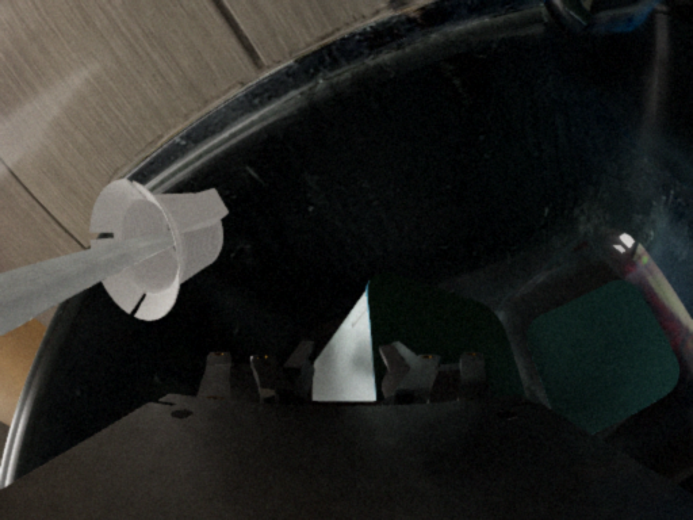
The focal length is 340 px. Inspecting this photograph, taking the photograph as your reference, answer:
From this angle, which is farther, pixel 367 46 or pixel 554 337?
pixel 554 337

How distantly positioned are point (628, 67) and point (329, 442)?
1.117 ft

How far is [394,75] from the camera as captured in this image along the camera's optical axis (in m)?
0.214

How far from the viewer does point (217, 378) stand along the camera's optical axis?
0.305 feet

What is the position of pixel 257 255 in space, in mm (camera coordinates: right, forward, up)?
(-84, 316, 4)

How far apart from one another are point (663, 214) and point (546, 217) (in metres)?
0.124

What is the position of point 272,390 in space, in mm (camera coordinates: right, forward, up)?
(-20, 86, -35)

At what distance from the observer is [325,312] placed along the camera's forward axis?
0.371 metres

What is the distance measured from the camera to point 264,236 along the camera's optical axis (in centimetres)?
30.2

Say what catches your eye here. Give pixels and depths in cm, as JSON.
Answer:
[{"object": "curved tube", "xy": [574, 22], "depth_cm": 13.4}]

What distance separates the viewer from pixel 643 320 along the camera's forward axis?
223mm

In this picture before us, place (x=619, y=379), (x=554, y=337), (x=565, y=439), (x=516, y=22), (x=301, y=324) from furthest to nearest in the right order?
(x=301, y=324) > (x=554, y=337) > (x=619, y=379) > (x=516, y=22) > (x=565, y=439)

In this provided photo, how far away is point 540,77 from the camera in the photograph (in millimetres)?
207

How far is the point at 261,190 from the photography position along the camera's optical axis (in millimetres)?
272

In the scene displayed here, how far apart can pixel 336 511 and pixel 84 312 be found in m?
0.264

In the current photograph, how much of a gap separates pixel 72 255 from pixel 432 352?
0.677ft

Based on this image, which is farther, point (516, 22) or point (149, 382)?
point (149, 382)

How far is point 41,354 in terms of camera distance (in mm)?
168
